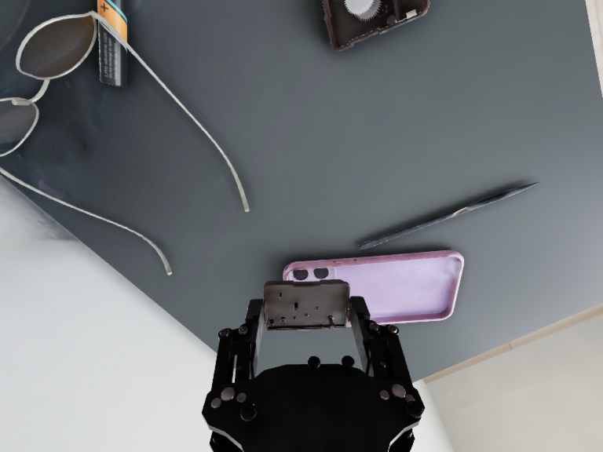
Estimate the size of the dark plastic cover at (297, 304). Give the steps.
Real span ≈ 5.7 cm
Endpoints: (263, 304), (351, 304)
Span in the image = 351 - 263 = 88 px
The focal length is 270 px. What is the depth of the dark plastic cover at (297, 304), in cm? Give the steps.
Depth = focal length × real span / span in the image = 270 × 5.7 / 88 = 17.5 cm
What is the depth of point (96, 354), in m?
0.214
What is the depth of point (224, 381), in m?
0.122
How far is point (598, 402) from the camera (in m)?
1.018
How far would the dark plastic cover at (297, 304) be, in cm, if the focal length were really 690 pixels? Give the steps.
Depth = focal length × real span / span in the image = 690 × 5.7 / 88 = 44.7 cm
